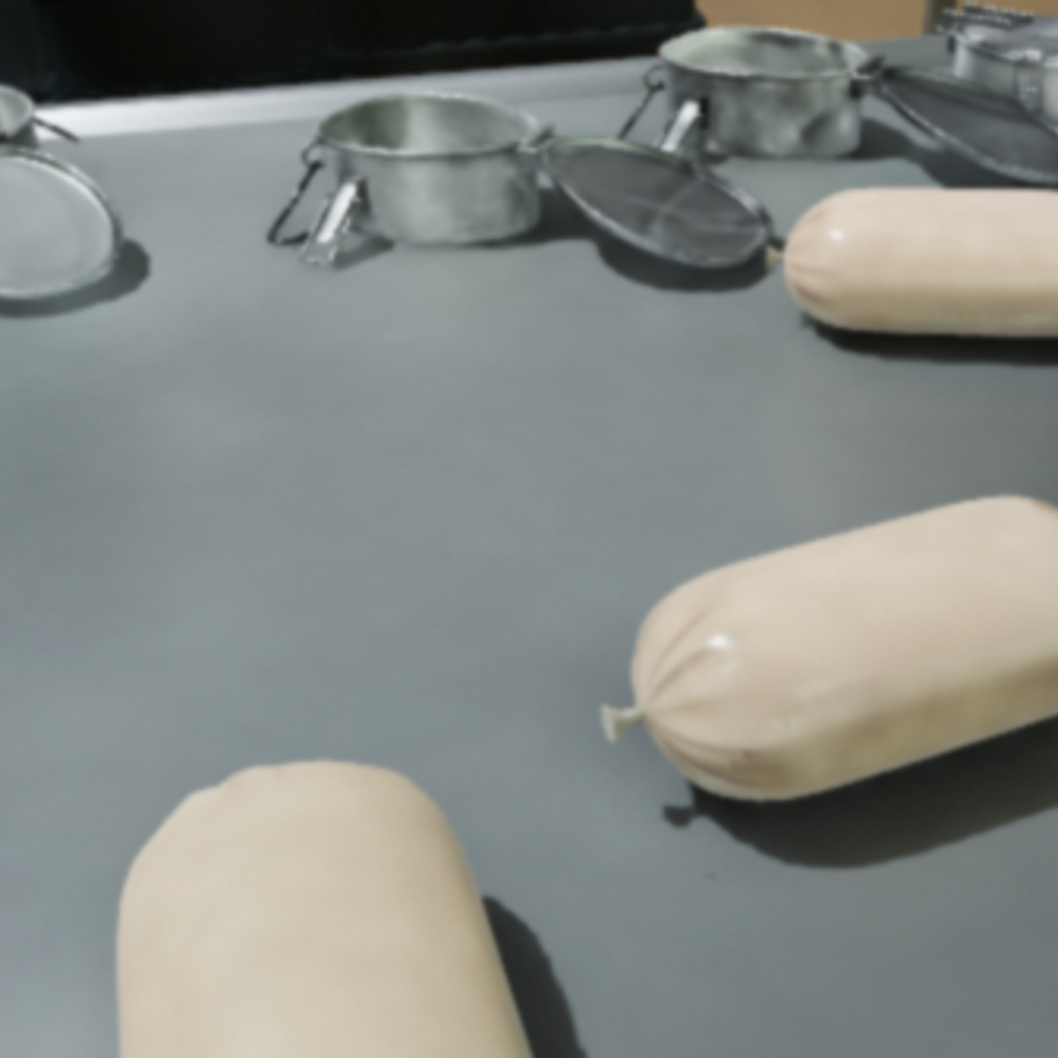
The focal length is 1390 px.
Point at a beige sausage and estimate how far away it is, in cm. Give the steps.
Pixel: (744, 647)
Edge pixels: (846, 532), (909, 764)
Size in the image = √((909 − 846)² + (764 − 532)²) = 240 px
Physical size ≈ 8.5 cm
Depth = focal length × physical size ÷ size in the image = 1390 × 8.5 ÷ 240 = 49.2 cm
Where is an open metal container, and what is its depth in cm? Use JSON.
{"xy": [795, 77], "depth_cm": 98.8}
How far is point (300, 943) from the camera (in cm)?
35.4
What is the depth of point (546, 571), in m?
0.613
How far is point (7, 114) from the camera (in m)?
1.068
